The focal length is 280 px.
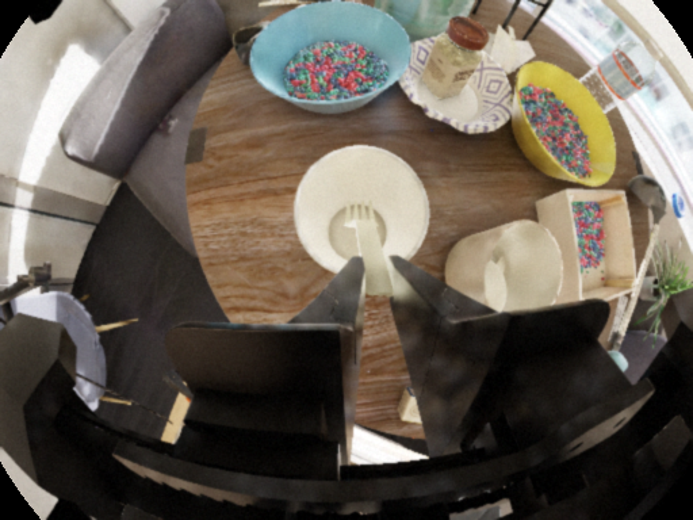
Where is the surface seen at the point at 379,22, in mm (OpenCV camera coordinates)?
(40, -286, 244)

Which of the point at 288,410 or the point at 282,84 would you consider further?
the point at 282,84

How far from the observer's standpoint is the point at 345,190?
0.241 metres

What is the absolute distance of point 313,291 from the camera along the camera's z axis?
0.285 m

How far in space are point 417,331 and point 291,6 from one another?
50.2 cm

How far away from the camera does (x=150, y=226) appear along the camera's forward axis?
1.344 m

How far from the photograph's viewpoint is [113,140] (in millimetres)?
808

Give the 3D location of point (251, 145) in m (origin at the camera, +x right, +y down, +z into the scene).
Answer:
(-0.113, -0.135, 0.294)

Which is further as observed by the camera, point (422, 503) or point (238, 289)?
point (238, 289)

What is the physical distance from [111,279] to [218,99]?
1739mm

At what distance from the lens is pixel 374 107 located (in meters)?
0.295

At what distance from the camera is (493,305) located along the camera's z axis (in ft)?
0.515

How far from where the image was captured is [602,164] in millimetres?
236

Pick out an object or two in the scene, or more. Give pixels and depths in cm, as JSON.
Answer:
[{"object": "cream fork", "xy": [374, 270], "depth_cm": 10.6}, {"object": "yellow bowl", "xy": [548, 133], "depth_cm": 25.8}, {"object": "clear water bottle", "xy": [601, 80], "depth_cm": 19.6}, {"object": "ladle", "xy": [650, 191], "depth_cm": 22.6}, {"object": "spice jar", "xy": [462, 64], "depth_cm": 21.8}, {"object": "blue bowl", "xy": [349, 75], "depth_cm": 26.7}]

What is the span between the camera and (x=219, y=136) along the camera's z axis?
11.65 inches

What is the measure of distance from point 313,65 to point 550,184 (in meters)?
0.341

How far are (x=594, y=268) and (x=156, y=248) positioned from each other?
1.795 metres

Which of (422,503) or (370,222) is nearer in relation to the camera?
(422,503)
